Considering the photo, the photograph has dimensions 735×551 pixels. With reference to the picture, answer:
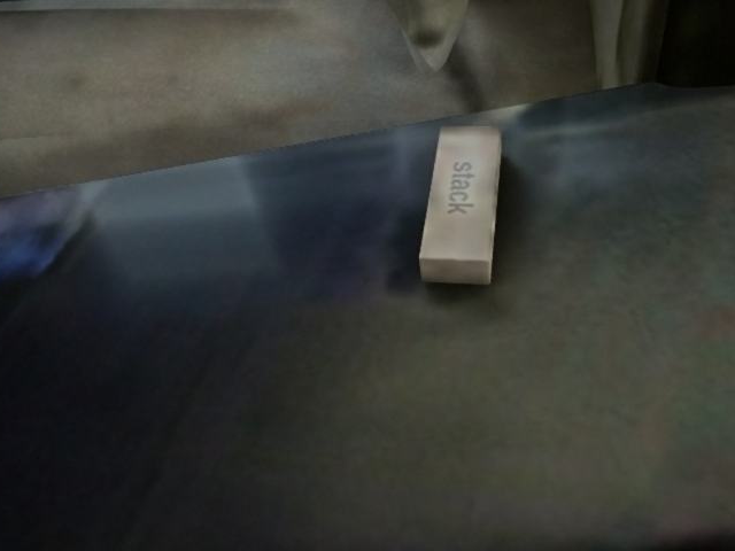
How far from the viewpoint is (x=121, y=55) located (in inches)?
20.60

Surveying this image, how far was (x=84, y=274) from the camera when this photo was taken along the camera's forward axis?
316mm

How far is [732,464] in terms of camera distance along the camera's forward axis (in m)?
0.226

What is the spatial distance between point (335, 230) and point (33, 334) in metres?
0.126

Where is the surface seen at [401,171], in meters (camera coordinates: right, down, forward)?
(0.015, -0.045, 0.332)

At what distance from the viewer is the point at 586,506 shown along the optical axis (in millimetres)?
224

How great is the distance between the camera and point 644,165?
313 millimetres

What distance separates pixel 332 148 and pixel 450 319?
0.114 metres

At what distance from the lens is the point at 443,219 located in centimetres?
28.9

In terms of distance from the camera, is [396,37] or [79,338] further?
[396,37]

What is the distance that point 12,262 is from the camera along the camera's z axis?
12.90 inches

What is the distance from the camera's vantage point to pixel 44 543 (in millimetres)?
240

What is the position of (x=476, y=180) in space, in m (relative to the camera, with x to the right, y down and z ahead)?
(0.043, -0.037, 0.300)

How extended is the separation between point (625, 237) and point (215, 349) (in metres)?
0.160

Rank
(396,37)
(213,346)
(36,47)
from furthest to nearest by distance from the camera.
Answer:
(36,47), (396,37), (213,346)

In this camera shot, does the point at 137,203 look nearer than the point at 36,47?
Yes

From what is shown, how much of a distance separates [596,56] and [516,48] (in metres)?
0.051
